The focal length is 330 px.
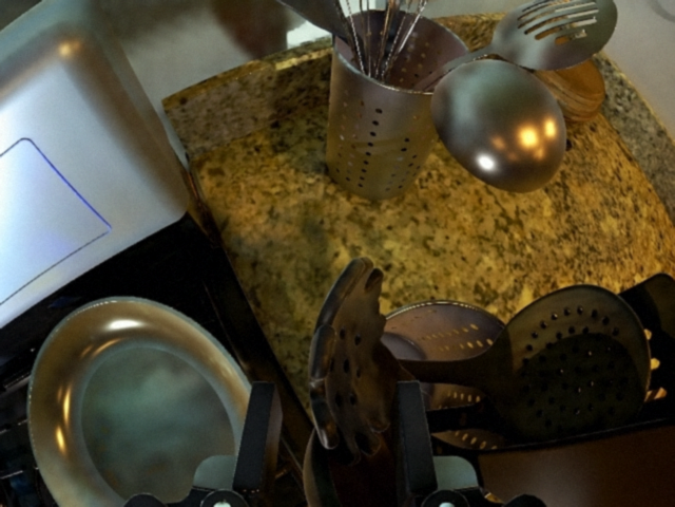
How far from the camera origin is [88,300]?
0.28m

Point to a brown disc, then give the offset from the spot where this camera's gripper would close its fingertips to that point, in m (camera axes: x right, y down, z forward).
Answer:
(589, 100), offset (0.417, -0.301, 0.296)

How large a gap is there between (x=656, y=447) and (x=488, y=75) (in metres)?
0.19

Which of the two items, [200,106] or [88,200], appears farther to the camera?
[200,106]

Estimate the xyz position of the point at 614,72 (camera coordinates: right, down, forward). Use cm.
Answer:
(53.4, -34.9, 41.5)

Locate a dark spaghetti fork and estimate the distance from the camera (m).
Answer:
[342, 424], 0.112 m

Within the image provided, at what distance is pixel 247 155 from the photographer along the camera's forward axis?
0.40 metres

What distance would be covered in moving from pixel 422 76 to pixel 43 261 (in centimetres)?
38.9

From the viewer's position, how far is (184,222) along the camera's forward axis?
27.4cm

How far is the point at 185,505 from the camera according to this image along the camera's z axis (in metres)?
0.06

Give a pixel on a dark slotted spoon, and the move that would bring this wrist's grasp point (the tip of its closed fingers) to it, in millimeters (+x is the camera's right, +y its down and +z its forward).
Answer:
[509,397], offset (91, 28, 44)

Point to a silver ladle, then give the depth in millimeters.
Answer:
(501, 118), 143 millimeters

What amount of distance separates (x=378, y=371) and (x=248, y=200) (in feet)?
0.92

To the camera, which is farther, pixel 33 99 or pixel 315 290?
pixel 315 290

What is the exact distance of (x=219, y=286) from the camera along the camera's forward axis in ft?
1.10

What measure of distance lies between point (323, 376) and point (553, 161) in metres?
0.16

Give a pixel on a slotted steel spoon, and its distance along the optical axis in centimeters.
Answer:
(519, 54), 17.7 centimeters

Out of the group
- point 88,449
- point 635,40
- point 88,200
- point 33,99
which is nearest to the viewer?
point 33,99

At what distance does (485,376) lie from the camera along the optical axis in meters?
0.16

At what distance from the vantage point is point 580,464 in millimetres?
93

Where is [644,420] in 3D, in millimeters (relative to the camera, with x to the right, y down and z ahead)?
(134, 73, 87)

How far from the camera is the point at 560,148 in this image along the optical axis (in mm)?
151
